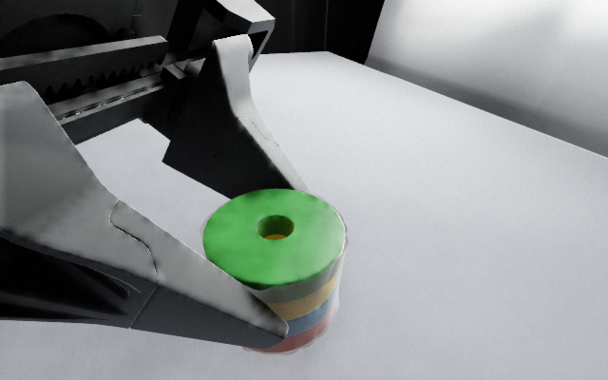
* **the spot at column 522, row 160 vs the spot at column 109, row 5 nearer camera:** spot at column 109, row 5
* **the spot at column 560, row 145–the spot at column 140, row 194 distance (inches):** 17
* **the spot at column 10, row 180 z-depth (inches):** 2
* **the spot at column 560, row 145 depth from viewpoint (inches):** 13
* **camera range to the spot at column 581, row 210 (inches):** 9
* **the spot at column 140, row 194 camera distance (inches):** 9
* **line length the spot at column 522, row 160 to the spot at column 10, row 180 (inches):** 14
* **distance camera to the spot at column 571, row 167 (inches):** 11
